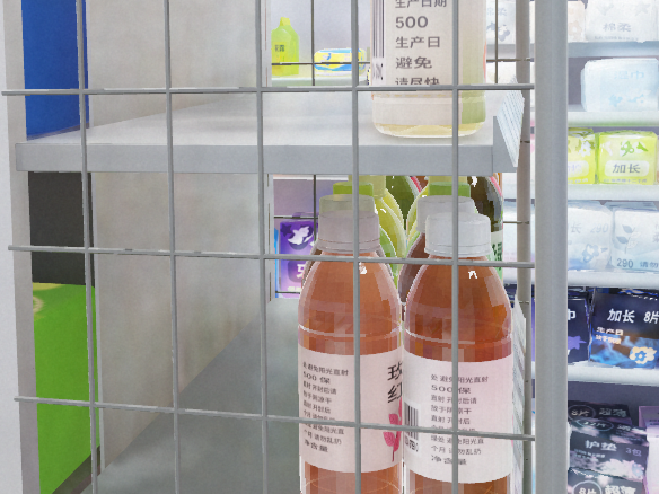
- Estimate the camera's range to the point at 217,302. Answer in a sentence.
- The point at 217,302 lies at roughly 1114 mm from the camera.
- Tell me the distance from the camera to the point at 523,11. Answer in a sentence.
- The point at 523,11 lies at roughly 1262 mm from the camera.
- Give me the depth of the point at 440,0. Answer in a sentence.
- The camera is separated from the point at 440,0 by 617 mm.
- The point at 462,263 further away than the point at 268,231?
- no
